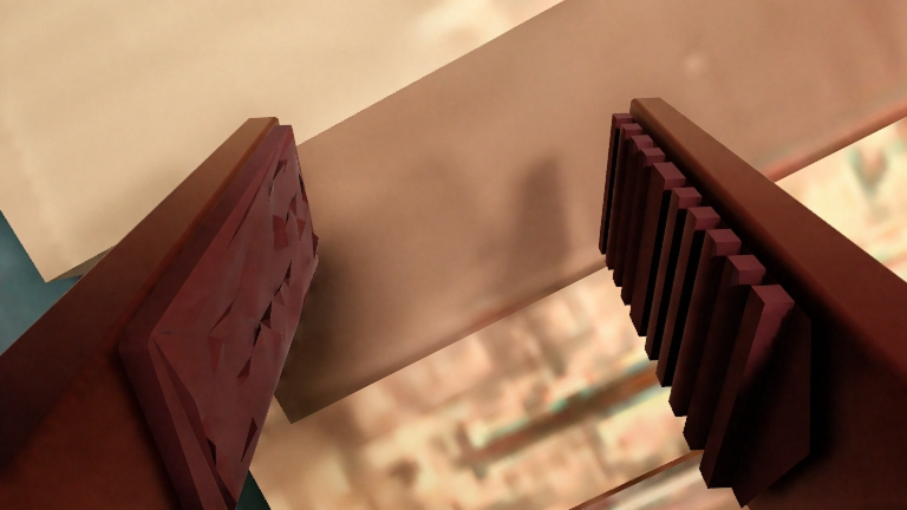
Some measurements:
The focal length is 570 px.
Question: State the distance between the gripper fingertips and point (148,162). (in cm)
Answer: 6.6 centimeters.

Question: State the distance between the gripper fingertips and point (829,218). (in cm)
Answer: 7.6 centimeters.

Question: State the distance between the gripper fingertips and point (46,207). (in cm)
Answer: 8.4 centimeters.

